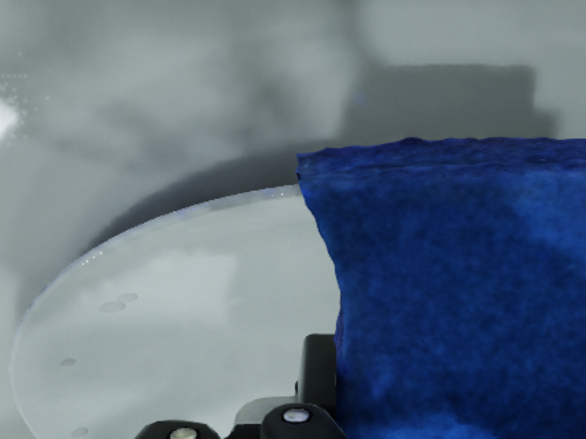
farther from camera: point (29, 310) than point (249, 313)?
Answer:
No.
farther from camera: point (21, 158) than point (465, 414)?
Answer:
Yes.
farther from camera: point (14, 270) than point (323, 434)?
Answer:
Yes.
What is the depth value of point (368, 121) (cm)?
Answer:
19.0
Now find how far point (323, 434) is from point (14, 270). Answer in cm.
Answer:
17.1
What is the distance between point (465, 414) and point (29, 310), measured point to point (cm)?
Answer:
14.0
Between point (21, 158) and point (368, 121), how far is it (cm)?
Answer:
10.2
